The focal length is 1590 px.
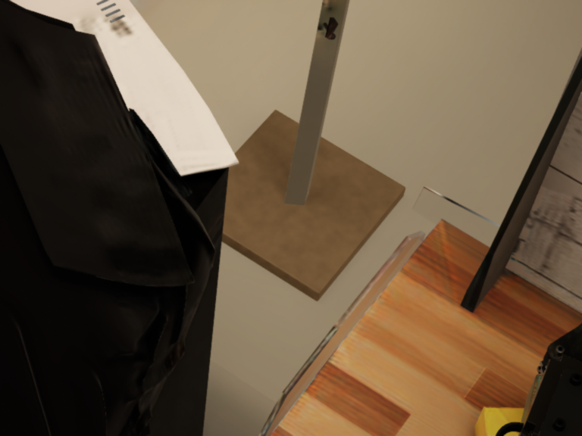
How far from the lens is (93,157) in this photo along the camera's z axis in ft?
3.719

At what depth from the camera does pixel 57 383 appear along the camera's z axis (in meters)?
1.045

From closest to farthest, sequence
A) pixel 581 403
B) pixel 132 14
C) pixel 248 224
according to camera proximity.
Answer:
pixel 581 403, pixel 132 14, pixel 248 224

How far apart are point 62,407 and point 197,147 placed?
0.251 metres

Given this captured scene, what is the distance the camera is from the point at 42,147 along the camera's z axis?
113.4 centimetres

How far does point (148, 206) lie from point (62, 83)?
13.2cm

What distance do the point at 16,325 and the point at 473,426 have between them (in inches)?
12.11

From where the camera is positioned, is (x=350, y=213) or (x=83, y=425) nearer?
(x=83, y=425)

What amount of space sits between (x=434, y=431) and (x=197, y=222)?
0.236 metres

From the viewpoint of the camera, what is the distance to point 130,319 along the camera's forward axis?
1.073m

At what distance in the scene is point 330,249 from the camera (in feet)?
5.688

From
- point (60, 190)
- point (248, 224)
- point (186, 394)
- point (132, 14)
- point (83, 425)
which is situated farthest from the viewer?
point (248, 224)

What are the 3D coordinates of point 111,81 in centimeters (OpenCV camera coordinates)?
(-13.4, -10.2, 118.6)

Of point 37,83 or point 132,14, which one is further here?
point 132,14

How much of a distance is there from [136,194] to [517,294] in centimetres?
27.5

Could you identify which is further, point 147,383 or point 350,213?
point 350,213

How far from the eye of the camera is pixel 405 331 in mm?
1069

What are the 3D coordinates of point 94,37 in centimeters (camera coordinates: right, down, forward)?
(-15.0, -13.8, 121.6)

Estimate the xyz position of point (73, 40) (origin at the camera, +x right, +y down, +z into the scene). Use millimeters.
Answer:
(-165, -135, 1211)

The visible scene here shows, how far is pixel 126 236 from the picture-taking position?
1094 mm

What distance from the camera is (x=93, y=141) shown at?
3.749 feet

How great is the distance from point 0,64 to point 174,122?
13.7cm

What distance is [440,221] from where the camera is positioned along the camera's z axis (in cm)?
112.5
